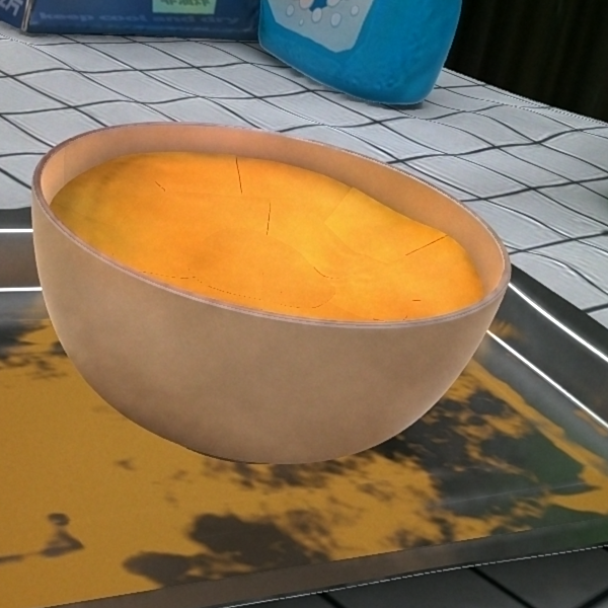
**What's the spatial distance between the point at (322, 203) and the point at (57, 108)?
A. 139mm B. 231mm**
B

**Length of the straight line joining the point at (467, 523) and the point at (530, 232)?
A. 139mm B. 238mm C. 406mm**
B

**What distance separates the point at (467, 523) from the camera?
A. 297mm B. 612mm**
A

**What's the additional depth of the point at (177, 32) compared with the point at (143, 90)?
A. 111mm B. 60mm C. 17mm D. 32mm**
A

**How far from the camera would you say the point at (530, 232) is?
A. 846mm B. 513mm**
B

